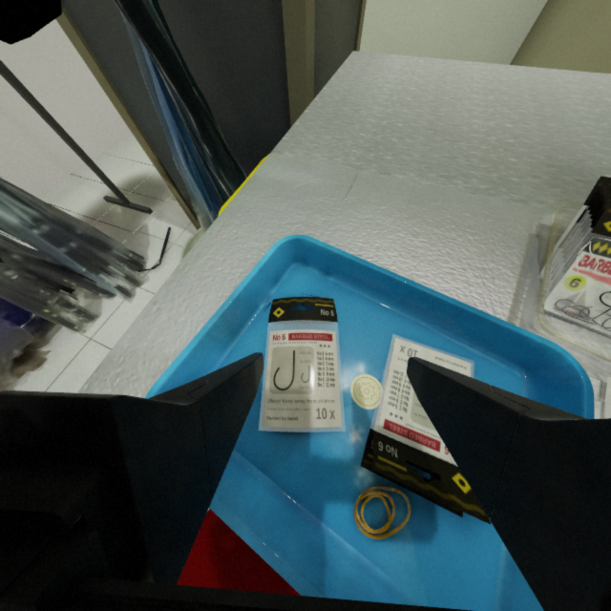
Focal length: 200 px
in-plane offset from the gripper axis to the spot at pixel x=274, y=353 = 4.7 cm to the left / 2.7 cm down
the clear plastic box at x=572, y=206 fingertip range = 34.6 cm
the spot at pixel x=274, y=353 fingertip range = 8.4 cm
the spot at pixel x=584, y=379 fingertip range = 19.0 cm
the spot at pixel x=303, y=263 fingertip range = 14.2 cm
